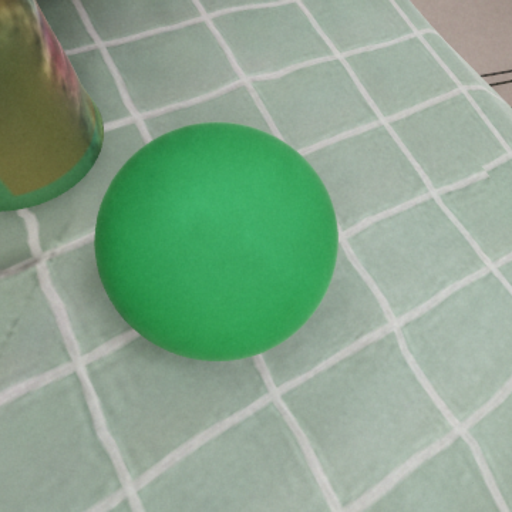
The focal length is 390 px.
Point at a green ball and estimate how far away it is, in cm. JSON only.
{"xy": [236, 243], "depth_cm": 7.9}
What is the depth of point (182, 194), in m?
0.079
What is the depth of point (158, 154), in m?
0.085
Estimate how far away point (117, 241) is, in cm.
8.2
